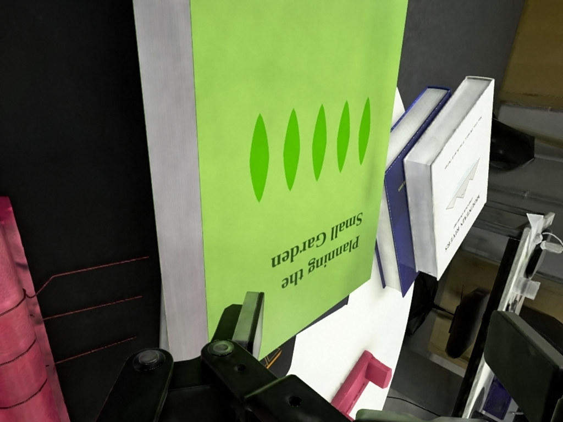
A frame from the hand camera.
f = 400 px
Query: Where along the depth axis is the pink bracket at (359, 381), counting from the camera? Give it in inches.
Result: about 25.7 inches
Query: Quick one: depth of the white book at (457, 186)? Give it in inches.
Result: about 21.4 inches
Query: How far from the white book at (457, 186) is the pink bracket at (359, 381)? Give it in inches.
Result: about 13.6 inches
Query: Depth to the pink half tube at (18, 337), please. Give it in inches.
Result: about 8.0 inches
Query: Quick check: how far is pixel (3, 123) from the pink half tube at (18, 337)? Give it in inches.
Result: about 4.2 inches
